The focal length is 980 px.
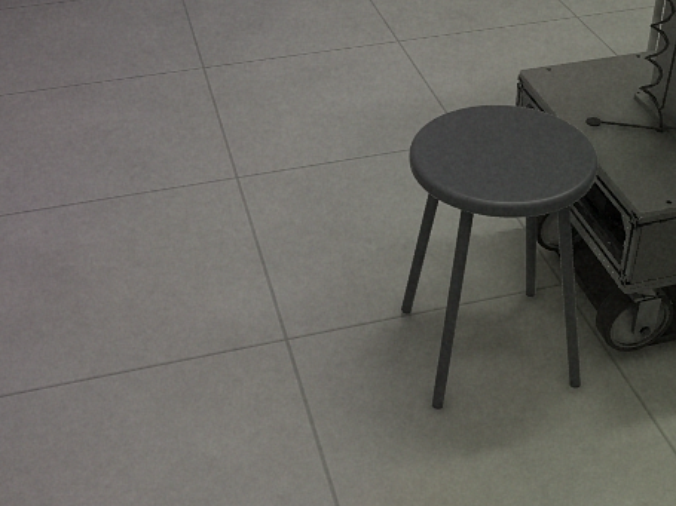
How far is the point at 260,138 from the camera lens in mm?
2571

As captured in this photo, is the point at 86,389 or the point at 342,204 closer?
the point at 86,389

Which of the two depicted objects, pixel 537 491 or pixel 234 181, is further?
pixel 234 181

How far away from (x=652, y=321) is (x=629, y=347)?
86 mm

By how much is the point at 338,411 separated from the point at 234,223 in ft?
2.090

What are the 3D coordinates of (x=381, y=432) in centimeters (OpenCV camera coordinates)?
(7.8, 32.4, 177.6)

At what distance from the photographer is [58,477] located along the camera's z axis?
1726 millimetres

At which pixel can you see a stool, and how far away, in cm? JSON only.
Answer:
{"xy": [479, 161], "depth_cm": 162.5}

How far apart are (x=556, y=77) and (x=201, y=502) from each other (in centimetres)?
105.0

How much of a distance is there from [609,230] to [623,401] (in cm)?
32.4

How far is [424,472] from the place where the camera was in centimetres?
170.3

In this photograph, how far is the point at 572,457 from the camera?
1.715 m

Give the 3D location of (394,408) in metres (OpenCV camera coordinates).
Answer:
(0.105, 0.288, 1.820)

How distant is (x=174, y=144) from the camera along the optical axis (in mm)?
2560

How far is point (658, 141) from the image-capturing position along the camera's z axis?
1736mm

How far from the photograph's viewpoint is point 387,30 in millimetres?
3053

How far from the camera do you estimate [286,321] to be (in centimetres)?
201.6

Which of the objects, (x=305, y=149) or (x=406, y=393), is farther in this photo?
(x=305, y=149)
